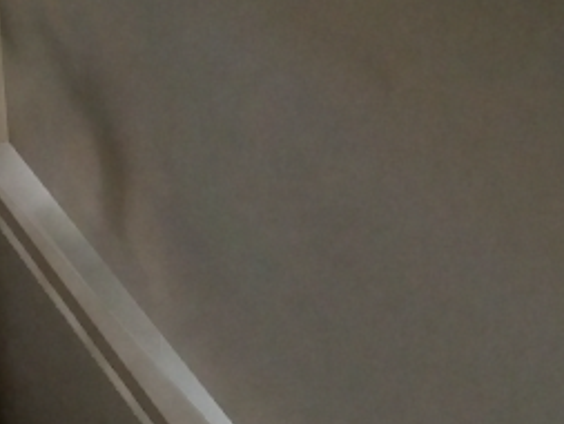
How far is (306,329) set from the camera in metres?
0.26

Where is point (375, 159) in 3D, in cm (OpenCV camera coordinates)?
(2.3, -1.3, 21.0)

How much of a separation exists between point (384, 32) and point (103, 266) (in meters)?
0.23

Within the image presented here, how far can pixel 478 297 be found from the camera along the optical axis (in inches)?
7.70

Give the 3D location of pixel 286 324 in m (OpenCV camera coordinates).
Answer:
(0.002, 0.037, 0.273)

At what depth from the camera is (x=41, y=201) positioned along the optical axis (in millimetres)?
410

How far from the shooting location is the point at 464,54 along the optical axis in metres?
0.18

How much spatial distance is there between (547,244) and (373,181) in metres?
0.05

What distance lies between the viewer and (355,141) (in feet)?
0.70

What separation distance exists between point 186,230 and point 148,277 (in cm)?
5.1

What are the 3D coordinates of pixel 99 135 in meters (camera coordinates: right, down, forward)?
(-0.073, -0.031, 0.345)

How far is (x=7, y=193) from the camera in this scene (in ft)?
1.35

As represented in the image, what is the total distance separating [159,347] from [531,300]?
0.678ft

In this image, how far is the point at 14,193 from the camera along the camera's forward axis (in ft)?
1.35

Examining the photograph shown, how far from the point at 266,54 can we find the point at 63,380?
0.24 m

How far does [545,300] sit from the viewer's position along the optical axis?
0.586 feet

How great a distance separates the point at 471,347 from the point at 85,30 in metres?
0.20

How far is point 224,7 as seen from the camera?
0.24 metres
